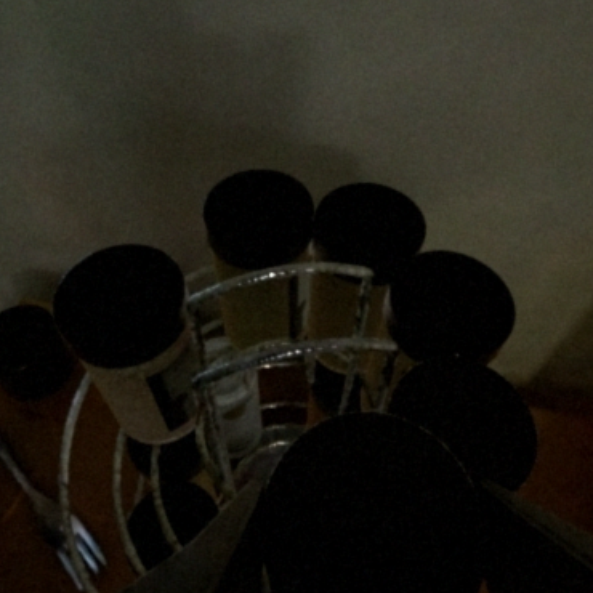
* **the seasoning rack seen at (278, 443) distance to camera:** 35.8 centimetres
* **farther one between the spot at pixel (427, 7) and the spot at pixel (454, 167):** the spot at pixel (454, 167)
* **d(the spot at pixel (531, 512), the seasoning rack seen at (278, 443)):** 27.4 centimetres
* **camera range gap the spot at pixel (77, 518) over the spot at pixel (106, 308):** 18.8 centimetres
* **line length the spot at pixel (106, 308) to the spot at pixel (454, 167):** 19.1 centimetres
